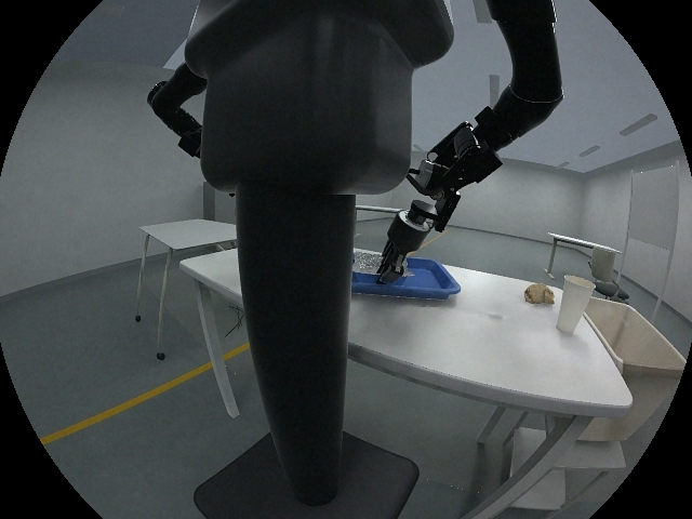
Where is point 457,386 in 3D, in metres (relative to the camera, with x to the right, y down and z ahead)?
(0.151, 0.171, 0.277)

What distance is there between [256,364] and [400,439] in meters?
0.947

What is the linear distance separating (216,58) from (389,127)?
0.665 ft

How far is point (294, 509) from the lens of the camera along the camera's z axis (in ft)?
1.234

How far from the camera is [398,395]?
1131 mm

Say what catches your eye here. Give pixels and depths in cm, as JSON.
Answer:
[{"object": "white paper cup", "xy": [573, 314], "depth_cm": 33.0}, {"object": "crumpled beige paper", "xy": [541, 293], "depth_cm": 48.4}]

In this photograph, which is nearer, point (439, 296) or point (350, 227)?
point (350, 227)

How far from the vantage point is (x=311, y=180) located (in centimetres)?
16.3

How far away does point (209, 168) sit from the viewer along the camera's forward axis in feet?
0.701

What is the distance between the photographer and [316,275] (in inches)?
8.62

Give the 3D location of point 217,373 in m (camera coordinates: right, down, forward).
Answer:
(-0.511, 0.455, 0.813)

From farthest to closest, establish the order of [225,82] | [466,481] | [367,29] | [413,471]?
[466,481] → [413,471] → [225,82] → [367,29]

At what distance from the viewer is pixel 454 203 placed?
0.410 metres

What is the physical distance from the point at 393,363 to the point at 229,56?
42.6 centimetres

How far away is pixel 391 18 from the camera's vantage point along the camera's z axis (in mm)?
125

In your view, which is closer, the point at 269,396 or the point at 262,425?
the point at 269,396

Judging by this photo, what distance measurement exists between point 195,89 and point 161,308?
1.258 metres

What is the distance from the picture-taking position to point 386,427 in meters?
0.922
